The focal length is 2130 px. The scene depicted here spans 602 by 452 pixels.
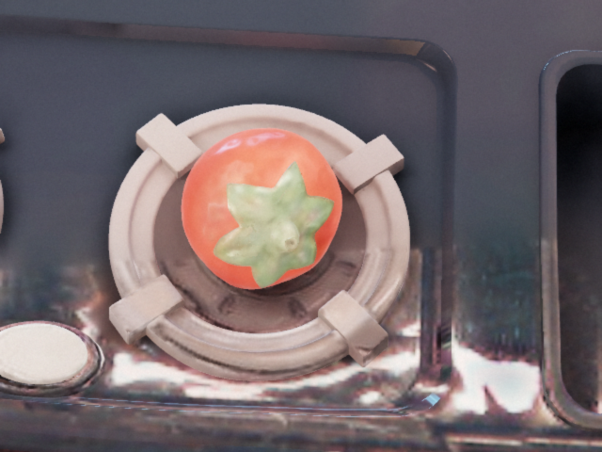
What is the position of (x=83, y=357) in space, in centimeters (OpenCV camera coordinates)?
(-5.6, 3.4, 55.0)

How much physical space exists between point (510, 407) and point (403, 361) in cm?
3.1

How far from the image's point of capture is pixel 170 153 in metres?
0.58

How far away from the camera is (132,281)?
1.838ft

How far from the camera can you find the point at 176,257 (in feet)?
1.86

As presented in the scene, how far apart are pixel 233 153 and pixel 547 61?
0.11 m

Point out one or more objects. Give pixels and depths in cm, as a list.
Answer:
- red toy fruit (245, 228): 53.1 cm

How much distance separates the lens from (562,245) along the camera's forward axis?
0.60m

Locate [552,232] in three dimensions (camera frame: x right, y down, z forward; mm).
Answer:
(67, 2, 570)

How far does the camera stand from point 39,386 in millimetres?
548

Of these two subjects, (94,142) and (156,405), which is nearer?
(156,405)

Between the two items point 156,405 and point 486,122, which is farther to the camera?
point 486,122

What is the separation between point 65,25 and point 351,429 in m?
0.15

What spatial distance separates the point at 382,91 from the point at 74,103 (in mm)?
86

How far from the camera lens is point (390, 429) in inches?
21.44

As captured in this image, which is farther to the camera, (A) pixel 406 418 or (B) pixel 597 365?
(B) pixel 597 365

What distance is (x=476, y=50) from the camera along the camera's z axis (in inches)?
23.57

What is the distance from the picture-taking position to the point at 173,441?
0.54 metres
